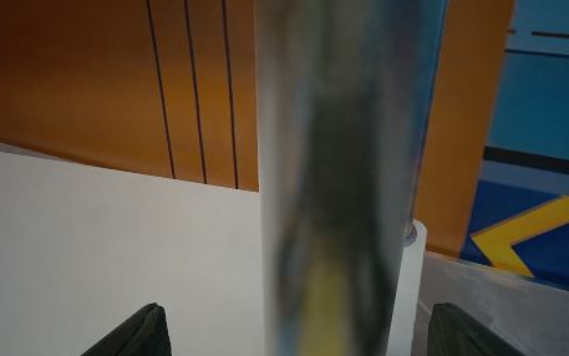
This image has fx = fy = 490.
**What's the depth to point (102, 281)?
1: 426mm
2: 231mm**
2: 231mm

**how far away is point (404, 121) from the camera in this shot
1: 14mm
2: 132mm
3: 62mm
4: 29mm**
3: 62mm

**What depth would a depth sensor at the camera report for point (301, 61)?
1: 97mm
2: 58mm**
2: 58mm

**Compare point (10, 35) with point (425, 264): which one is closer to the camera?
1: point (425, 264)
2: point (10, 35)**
1: point (425, 264)

